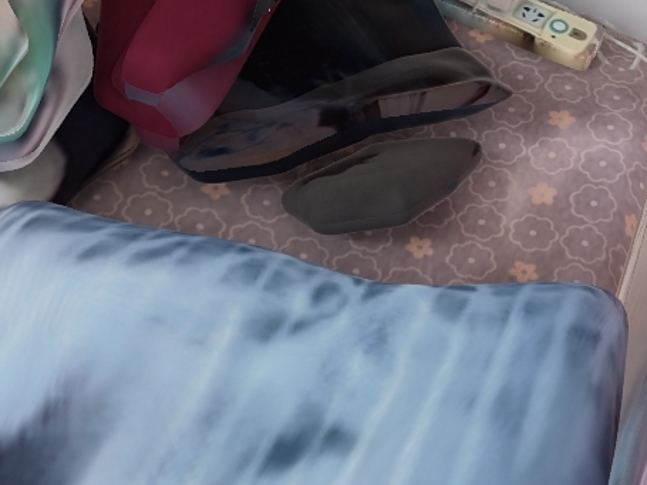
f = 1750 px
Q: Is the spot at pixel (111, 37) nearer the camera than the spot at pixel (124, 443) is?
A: Nope
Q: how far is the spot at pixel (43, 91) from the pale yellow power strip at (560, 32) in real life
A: 0.57 meters
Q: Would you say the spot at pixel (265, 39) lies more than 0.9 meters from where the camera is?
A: Yep
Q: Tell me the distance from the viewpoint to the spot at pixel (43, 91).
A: 1.47 meters
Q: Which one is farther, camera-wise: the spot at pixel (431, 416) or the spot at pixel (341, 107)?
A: The spot at pixel (341, 107)
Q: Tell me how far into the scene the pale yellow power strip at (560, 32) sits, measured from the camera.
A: 1.78 meters
